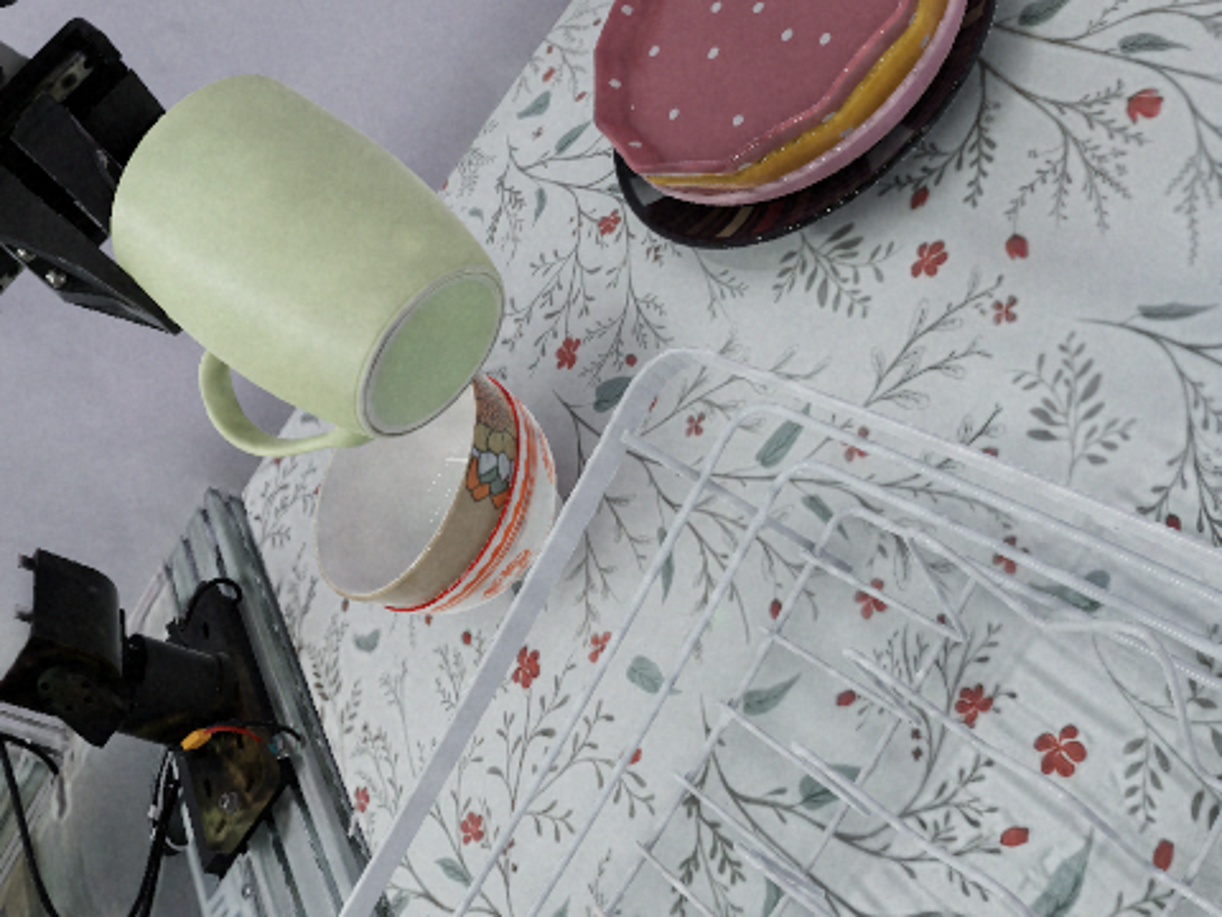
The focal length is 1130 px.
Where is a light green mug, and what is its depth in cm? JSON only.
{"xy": [322, 296], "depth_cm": 28.9}
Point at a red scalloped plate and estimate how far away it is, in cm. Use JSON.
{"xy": [815, 6], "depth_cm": 43.4}
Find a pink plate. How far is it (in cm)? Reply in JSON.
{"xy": [838, 154], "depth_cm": 41.0}
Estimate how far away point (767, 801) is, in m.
0.381
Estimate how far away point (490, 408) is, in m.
0.464
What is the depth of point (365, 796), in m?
0.569
